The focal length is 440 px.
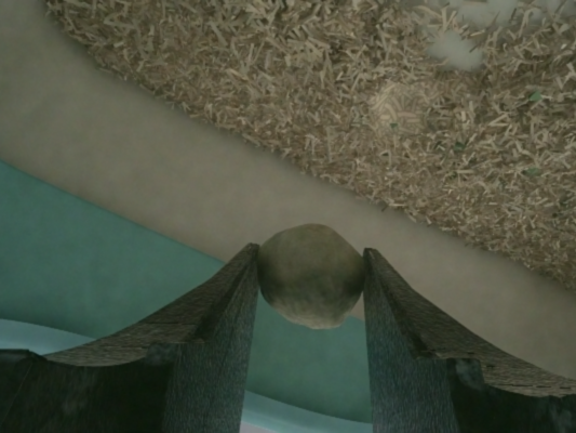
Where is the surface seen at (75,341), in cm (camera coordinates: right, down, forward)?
(-6.8, 4.0, 14.6)

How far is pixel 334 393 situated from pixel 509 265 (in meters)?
0.149

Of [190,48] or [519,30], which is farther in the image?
[190,48]

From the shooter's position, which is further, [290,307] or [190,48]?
[190,48]

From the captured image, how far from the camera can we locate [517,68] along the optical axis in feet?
0.612

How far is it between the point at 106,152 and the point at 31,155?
1.16 inches

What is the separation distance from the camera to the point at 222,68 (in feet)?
0.691

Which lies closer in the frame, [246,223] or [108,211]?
[108,211]

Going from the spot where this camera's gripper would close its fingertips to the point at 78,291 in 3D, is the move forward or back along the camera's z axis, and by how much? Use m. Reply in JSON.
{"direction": "forward", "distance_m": 0.026}

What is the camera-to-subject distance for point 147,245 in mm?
198

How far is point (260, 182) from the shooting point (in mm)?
234

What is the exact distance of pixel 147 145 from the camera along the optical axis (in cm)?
21.8

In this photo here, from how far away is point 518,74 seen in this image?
0.193m

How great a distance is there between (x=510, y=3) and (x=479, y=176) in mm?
83

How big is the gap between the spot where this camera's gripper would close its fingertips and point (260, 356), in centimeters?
7.0

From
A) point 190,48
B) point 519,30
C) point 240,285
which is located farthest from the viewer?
point 190,48

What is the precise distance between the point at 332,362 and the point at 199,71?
5.85 inches

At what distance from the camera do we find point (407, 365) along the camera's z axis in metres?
0.082

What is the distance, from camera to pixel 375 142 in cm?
22.1

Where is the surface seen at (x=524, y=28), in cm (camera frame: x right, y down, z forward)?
(9.8, -7.8, 18.0)

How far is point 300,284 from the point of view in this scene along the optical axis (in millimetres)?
130

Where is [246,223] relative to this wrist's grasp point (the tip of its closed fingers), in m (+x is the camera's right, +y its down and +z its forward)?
(-0.029, -0.004, 0.080)

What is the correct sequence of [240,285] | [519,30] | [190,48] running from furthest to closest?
[190,48], [519,30], [240,285]

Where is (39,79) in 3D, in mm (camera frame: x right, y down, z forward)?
(-111, -61, 203)

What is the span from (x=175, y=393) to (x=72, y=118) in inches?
7.03

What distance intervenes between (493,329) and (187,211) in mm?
183

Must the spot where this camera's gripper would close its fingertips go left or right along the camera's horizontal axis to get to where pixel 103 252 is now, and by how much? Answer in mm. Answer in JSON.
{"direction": "left", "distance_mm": 84}
